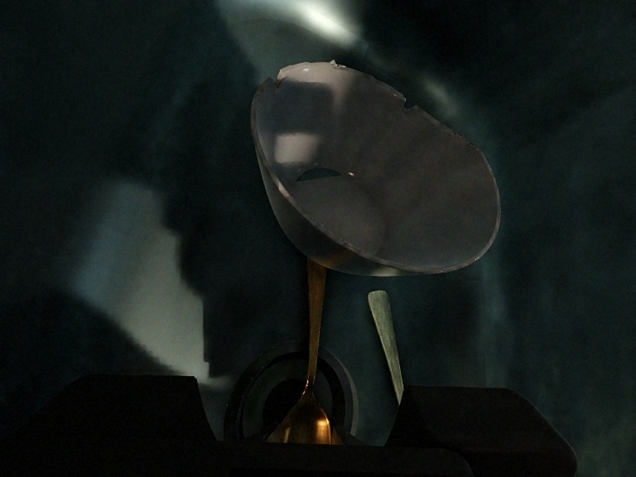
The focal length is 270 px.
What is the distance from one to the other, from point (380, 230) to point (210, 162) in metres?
0.144

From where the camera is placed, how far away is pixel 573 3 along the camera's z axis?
0.722 ft

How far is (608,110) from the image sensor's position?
213 mm

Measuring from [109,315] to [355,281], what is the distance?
16.4 centimetres

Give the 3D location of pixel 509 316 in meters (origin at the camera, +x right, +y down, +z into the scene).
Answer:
(0.165, 0.067, 0.233)

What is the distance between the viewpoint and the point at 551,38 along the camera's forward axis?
238mm

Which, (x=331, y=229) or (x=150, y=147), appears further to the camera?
(x=331, y=229)

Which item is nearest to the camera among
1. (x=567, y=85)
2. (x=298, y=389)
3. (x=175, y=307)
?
(x=175, y=307)

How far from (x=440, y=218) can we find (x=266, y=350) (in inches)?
6.11

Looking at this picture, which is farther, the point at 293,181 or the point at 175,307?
the point at 293,181

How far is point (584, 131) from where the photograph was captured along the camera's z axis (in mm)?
223

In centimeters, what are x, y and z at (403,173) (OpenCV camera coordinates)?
(7.3, -5.5, 23.1)

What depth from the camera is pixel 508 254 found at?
24.8 cm

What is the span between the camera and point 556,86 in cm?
24.4

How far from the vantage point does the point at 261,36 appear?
0.800ft

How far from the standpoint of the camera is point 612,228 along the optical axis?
19.3 centimetres

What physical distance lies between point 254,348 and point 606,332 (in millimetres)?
234
